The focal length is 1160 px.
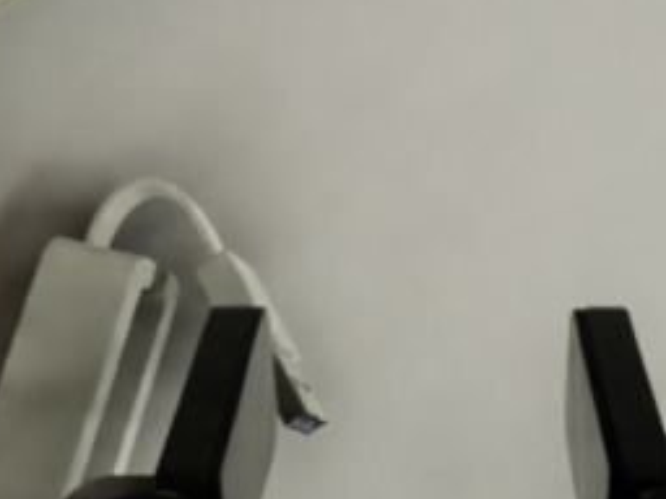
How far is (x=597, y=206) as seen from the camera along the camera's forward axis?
216 mm

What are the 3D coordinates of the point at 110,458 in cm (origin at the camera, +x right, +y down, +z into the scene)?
(-3.8, 3.6, 20.6)

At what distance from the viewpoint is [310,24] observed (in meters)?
0.23

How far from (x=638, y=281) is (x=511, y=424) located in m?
0.04

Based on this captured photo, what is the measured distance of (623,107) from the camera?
0.722ft

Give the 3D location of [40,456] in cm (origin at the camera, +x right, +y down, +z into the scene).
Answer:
(-4.6, 3.2, 18.8)

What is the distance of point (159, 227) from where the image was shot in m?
0.22

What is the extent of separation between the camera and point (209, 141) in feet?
0.74

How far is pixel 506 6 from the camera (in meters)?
0.23

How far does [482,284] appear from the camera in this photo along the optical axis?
0.705 ft

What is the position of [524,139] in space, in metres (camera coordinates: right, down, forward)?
(0.037, -0.021, 0.220)

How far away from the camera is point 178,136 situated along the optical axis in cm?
22.6

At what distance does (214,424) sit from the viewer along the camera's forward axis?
0.427 ft
